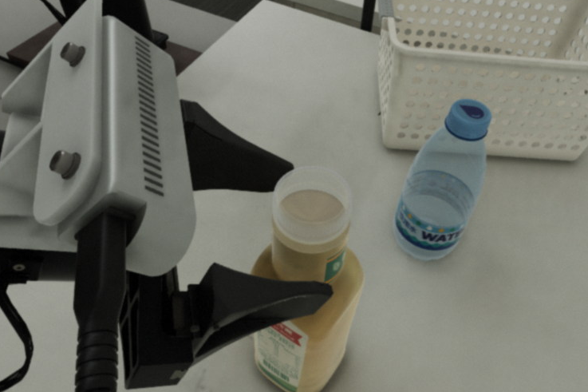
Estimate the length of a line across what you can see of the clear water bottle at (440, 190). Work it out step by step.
Real size ≈ 6.2 cm
Edge pixels: (406, 177), (476, 204)
Size in pixels = √((476 − 406)² + (204 − 177)²) = 75 px
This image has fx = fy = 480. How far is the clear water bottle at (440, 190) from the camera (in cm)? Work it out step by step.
Depth = focal length × real size ÷ size in pixels = 480 × 6.2 ÷ 75 = 39.7 cm
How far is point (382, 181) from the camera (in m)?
0.520
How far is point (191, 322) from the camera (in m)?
0.182
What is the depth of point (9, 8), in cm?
74.0
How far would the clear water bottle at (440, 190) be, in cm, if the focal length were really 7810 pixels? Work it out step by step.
Depth = focal length × real size ÷ size in pixels = 7810 × 6.2 ÷ 75 = 645.6 cm
